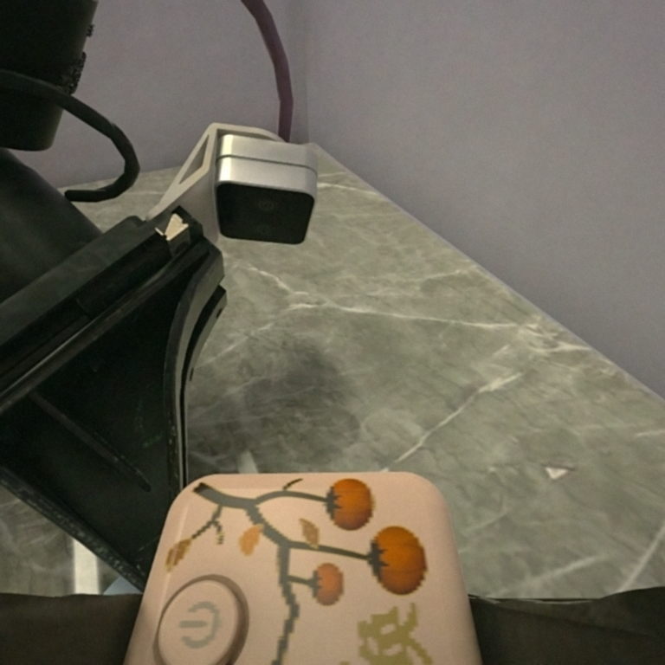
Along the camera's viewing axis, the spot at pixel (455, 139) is 0.328 meters out.
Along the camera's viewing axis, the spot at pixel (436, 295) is 0.303 meters out.
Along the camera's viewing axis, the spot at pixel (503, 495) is 0.191 meters out.
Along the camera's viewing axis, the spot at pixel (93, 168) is 0.508 meters out.
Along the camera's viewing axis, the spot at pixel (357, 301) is 0.299 meters out.
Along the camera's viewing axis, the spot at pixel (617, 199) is 0.229 meters out.
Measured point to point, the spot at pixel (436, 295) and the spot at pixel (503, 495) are 0.155 meters apart.
